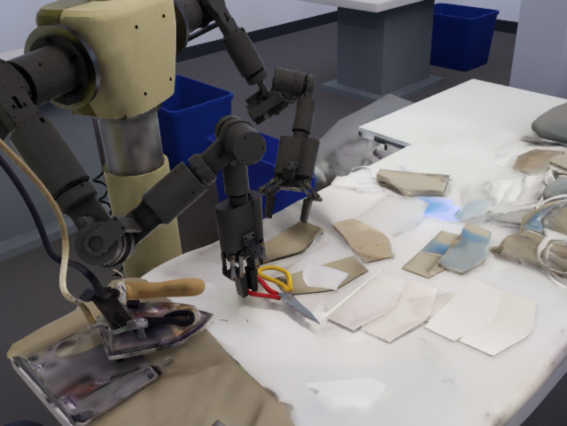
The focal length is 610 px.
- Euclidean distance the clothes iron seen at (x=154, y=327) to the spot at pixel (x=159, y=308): 50mm
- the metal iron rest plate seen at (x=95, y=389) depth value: 1060mm
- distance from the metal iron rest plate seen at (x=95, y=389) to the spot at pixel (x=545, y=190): 1105mm
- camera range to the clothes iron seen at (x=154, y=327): 1121mm
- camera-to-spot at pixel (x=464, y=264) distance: 1329mm
